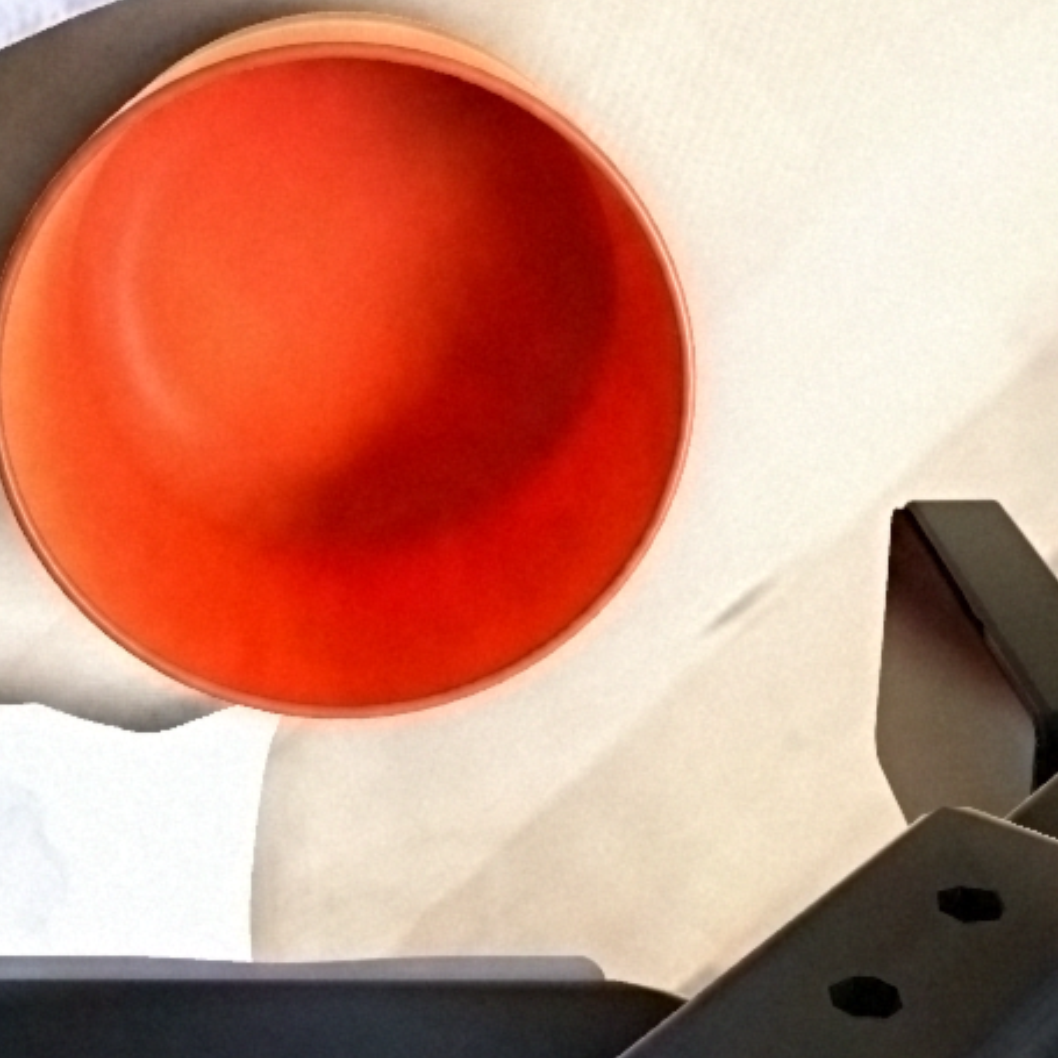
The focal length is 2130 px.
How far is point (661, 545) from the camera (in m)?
0.28
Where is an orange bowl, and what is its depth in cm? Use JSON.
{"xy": [405, 417], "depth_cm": 26.8}
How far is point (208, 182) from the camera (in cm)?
26.0
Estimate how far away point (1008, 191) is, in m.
0.27
